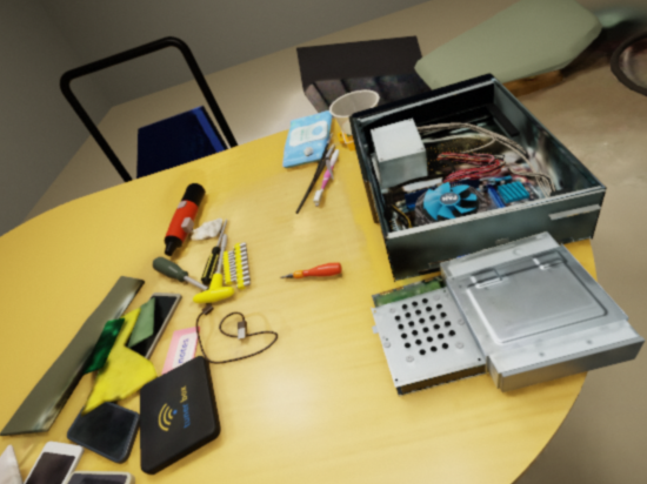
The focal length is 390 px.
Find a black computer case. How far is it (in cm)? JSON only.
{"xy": [380, 139], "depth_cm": 75.1}
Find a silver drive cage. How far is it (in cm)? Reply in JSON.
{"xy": [482, 313], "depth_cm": 46.5}
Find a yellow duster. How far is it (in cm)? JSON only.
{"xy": [111, 384], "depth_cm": 59.8}
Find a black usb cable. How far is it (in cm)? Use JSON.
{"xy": [240, 325], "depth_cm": 60.7}
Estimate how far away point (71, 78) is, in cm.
118.7
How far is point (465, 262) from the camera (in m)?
0.53
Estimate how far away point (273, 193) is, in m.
0.85
